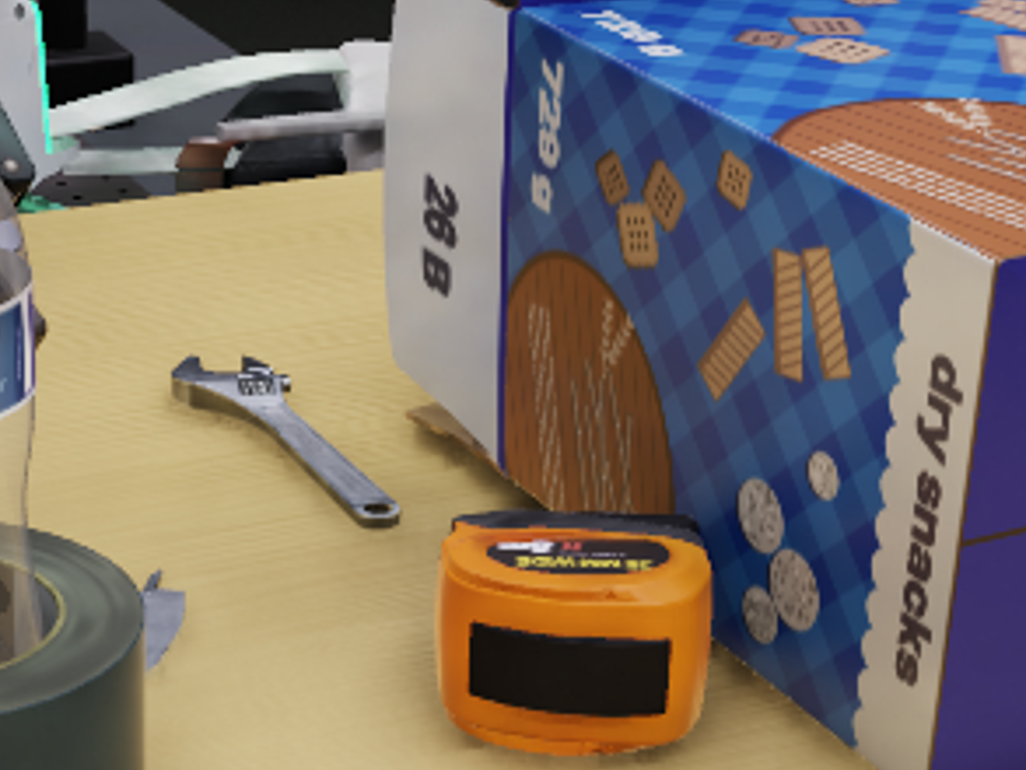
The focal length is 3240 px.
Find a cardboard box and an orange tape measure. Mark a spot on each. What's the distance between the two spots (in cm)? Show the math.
Cardboard box: at (1006, 523), depth ≈ 86.4 cm
Orange tape measure: at (618, 624), depth ≈ 90.0 cm
Offset in the image plane ≈ 10.5 cm
Depth offset = 90.0 − 86.4 = 3.6 cm
Total distance = √(offset in the image plane² + depth offset²) = √(10.5² + 3.6²) = 11.1 cm
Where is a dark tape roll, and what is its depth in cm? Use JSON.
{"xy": [22, 768], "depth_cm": 84.4}
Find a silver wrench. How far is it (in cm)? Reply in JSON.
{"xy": [358, 491], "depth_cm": 107.6}
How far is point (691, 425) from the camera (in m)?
0.964
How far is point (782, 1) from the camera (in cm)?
103.6
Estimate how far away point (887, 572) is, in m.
0.890
